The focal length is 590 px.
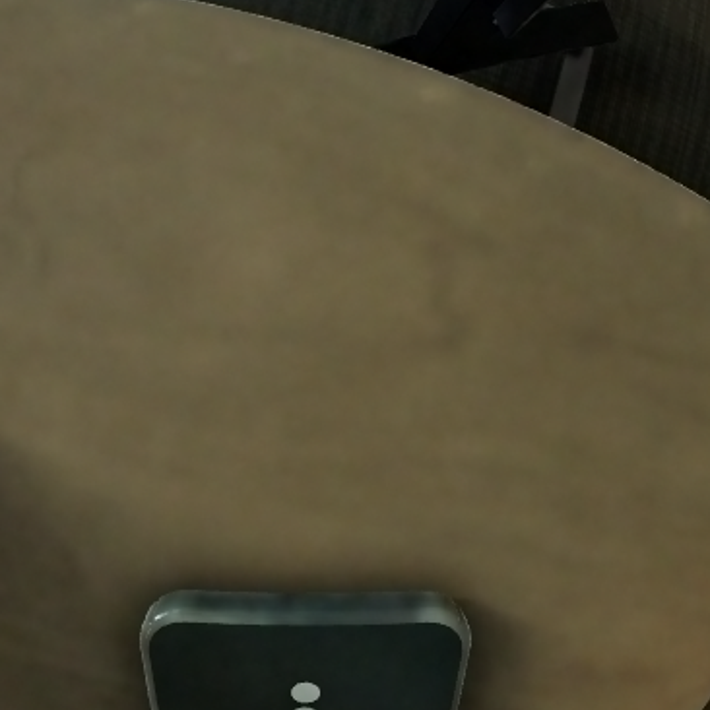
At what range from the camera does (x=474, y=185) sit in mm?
110

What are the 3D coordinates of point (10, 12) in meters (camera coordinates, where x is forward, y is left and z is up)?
(0.094, 0.070, 0.073)

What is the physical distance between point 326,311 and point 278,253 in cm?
1.4

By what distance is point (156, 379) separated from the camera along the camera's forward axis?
0.364 ft

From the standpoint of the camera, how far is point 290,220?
0.355ft

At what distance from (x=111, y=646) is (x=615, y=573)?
12.5 centimetres

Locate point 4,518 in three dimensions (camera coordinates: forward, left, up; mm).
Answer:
(113, 79, -37)

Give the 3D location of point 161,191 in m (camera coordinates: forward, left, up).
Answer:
(0.105, 0.036, 0.031)

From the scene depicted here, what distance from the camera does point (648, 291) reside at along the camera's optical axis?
11.8 centimetres

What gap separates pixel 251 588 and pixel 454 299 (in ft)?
0.248

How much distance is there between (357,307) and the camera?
112 millimetres

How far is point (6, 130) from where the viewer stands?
0.324 feet

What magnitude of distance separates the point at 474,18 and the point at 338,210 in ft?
1.890

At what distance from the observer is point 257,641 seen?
4.41 inches

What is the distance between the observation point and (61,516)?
0.114m

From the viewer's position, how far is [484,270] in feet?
0.372

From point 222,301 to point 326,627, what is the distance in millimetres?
70

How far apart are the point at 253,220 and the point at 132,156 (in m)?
0.027
